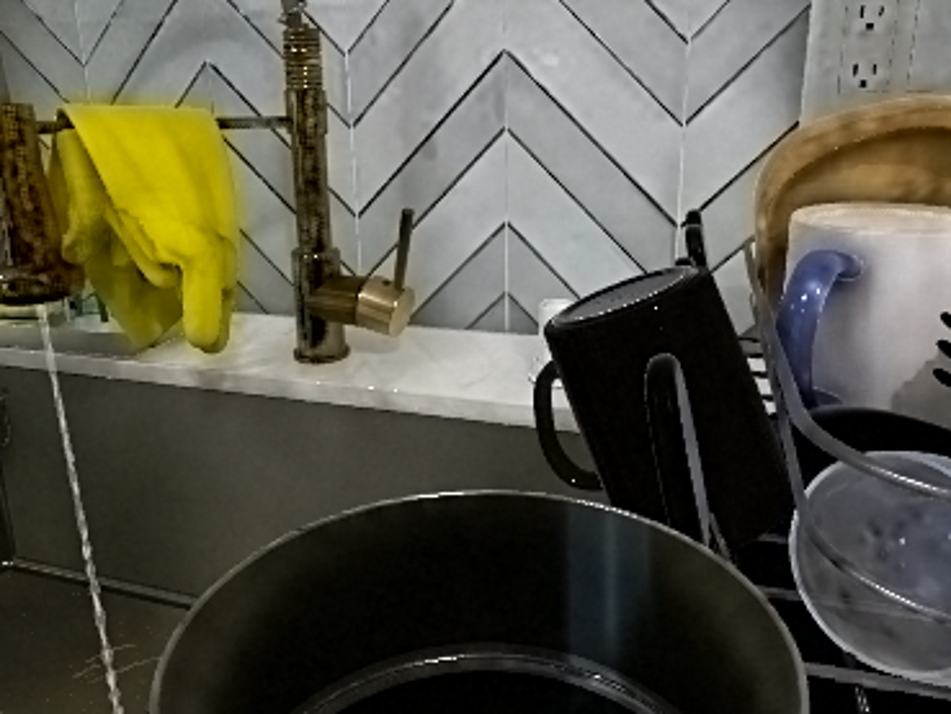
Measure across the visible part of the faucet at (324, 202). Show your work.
Real span ≈ 27.1 cm
Edges: (318, 28), (331, 363)
Span in the image = √((331 - 318)² + (363 - 28)²) = 335 px
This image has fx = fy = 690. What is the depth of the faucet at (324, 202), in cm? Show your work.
Distance = focal length · real span / span in the image = 690 · 27.1 / 335 = 55.8 cm
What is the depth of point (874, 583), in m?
0.173
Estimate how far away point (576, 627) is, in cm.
11.1
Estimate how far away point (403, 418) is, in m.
0.536
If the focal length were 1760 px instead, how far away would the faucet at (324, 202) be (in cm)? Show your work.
Distance = focal length · real span / span in the image = 1760 · 27.1 / 335 = 142.4 cm
